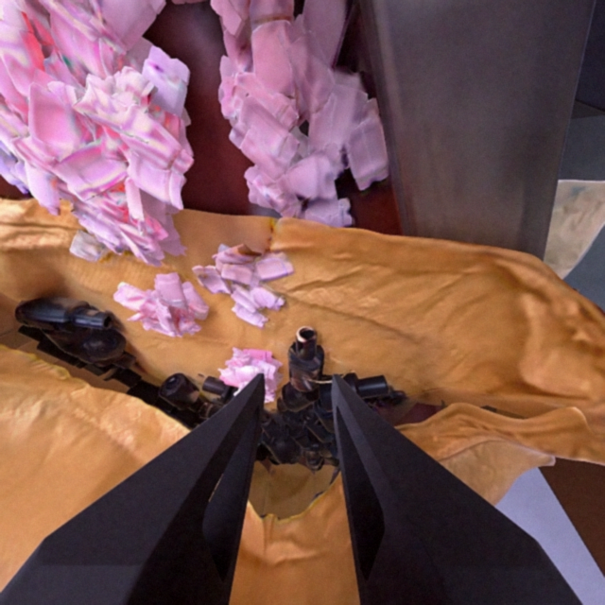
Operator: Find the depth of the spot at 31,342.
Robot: Approximately 195 mm.
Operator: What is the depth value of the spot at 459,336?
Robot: Approximately 101 mm.
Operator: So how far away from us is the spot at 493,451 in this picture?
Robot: Approximately 112 mm.
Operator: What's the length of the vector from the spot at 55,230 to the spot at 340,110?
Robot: Approximately 176 mm.
